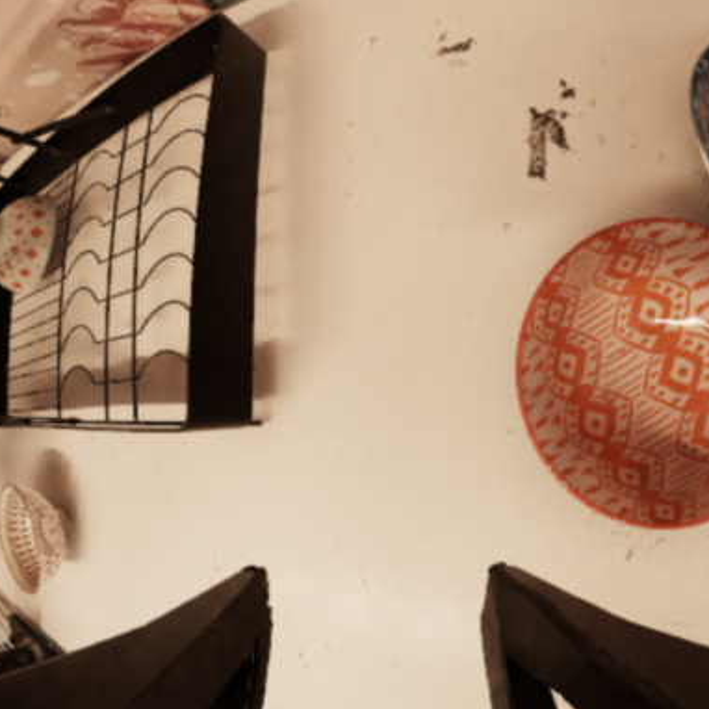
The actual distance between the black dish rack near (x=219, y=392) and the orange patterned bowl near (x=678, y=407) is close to 228 mm.
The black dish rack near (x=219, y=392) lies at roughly 248 mm from the camera.
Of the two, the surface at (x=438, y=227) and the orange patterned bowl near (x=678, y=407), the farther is the surface at (x=438, y=227).
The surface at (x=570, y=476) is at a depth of 163 mm.
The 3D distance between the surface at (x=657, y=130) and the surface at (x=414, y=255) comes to 155 mm.
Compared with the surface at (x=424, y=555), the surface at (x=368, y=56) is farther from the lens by 46 mm.
